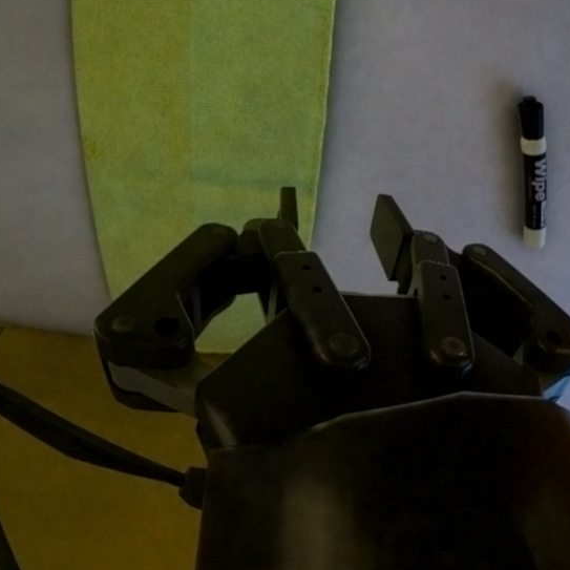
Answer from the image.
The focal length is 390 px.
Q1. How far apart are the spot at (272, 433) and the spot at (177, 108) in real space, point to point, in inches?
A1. 7.8 inches

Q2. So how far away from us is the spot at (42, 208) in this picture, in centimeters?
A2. 25.6 centimeters

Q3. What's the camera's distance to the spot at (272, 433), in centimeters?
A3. 6.7 centimeters

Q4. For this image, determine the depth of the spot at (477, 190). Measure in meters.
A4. 0.254 meters

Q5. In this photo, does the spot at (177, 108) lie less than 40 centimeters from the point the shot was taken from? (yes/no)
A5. yes

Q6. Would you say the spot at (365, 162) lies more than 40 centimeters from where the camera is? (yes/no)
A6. no

